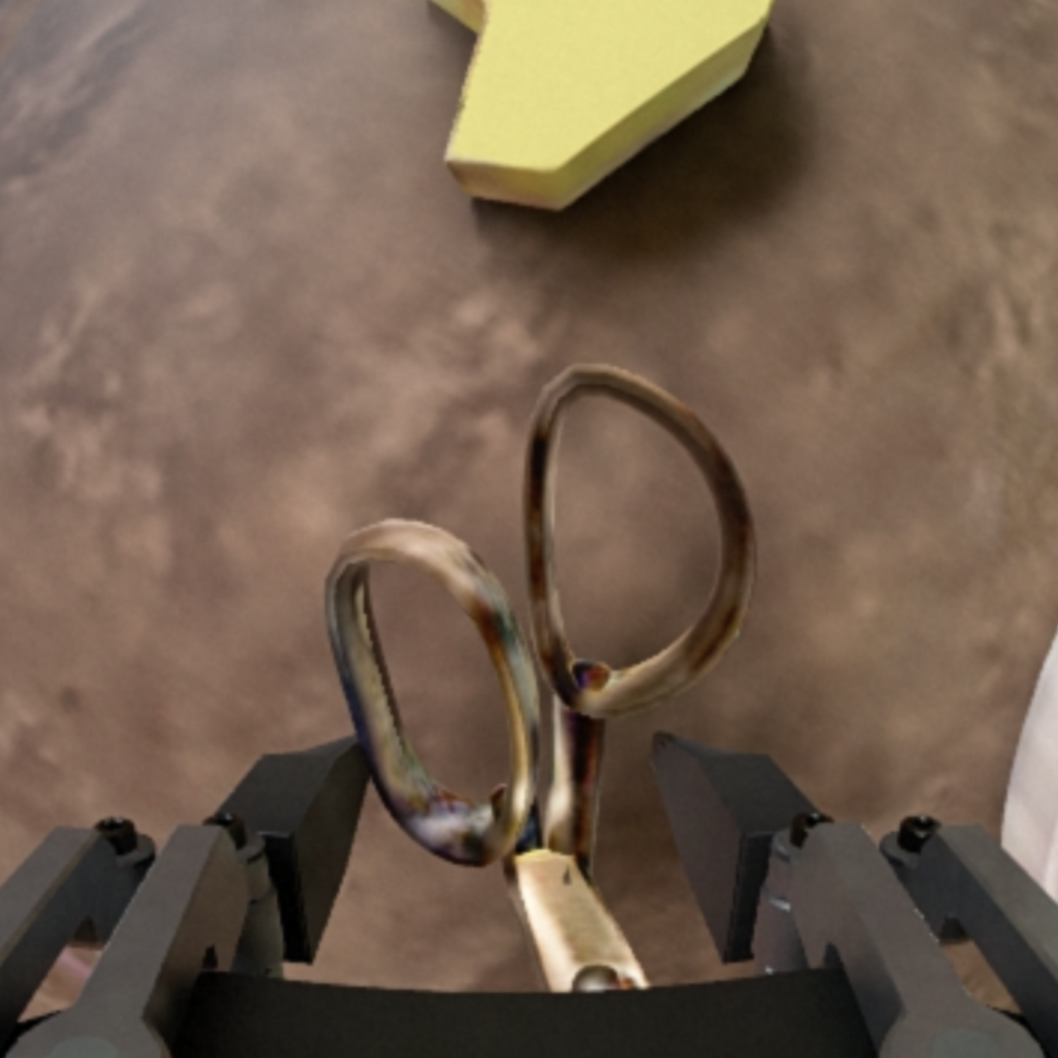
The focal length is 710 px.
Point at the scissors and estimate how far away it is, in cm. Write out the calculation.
Location: (433, 818)
Endpoints: (325, 611), (666, 703)
Size in the image = sqrt((666 - 325)**2 + (703 - 611)**2) = 353 px
True size ~ 6.0 cm
Depth = focal length * true size / size in the image = 710 * 6.0 / 353 = 12.1 cm
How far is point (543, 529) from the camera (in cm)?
11.4
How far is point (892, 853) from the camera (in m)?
0.07
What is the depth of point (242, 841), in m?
0.07
